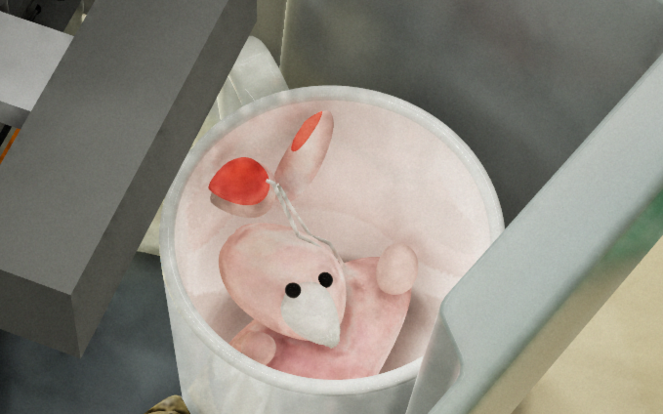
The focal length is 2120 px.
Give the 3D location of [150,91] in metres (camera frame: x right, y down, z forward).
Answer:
(-0.036, -0.023, 0.420)

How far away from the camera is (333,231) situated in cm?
55.4

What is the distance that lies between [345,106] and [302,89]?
11 millimetres

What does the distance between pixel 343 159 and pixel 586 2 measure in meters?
0.096

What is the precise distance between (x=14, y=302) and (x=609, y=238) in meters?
0.114

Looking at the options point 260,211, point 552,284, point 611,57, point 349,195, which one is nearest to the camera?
point 552,284

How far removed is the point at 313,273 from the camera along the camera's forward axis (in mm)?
516

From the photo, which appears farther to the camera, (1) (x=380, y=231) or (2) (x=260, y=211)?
(1) (x=380, y=231)

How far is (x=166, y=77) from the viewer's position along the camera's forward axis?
422 mm

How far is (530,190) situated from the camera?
1.678 feet

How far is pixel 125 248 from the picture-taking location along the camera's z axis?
42.1cm

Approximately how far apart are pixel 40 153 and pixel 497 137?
134mm

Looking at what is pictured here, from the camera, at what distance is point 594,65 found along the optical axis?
0.459 metres

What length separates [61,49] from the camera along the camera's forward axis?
0.426 meters

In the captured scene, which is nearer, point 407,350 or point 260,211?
point 260,211

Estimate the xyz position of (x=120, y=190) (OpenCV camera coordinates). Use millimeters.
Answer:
(-41, -3, 408)

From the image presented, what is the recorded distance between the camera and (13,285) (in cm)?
40.1
